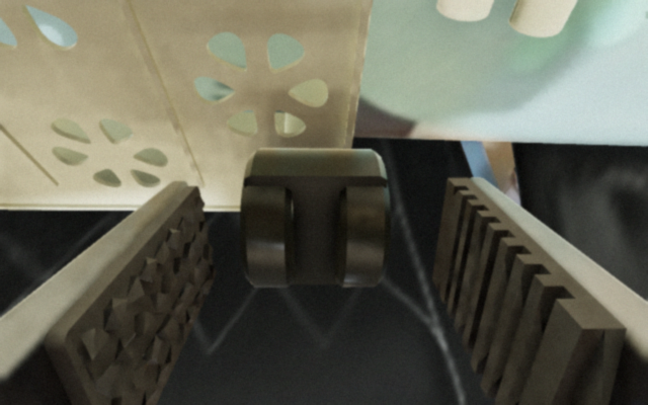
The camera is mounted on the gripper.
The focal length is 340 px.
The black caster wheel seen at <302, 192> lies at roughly 6.5 cm from the camera.
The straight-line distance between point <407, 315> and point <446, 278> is 16.2 cm.
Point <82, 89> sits 7.4 cm from the camera.
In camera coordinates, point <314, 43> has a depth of 6.6 cm.
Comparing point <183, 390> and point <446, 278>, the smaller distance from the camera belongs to point <446, 278>.
